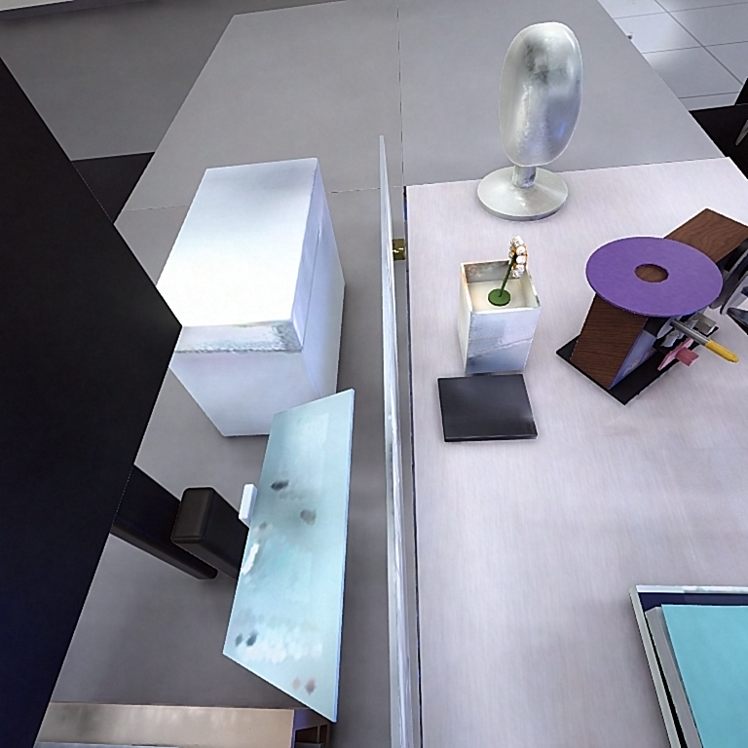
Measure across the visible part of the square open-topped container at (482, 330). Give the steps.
Actual size ≈ 14.7 cm
Opposite edges: (494, 260), (503, 371)
Size in pixels = √((503 - 494)² + (371 - 260)²) = 111 px
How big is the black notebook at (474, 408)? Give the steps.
Actual size ≈ 11.2 cm
Opposite edges: (441, 410), (530, 406)
Size in pixels = √((530 - 441)² + (410 - 406)²) = 89 px
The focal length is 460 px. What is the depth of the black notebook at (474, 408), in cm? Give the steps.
Depth = focal length × actual size / size in pixels = 460 × 11.2 / 89 = 57.9 cm
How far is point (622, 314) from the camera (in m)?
0.496
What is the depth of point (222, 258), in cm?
48.3
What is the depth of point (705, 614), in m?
0.350
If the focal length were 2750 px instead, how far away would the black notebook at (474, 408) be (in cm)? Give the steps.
Depth = focal length × actual size / size in pixels = 2750 × 11.2 / 89 = 346.1 cm
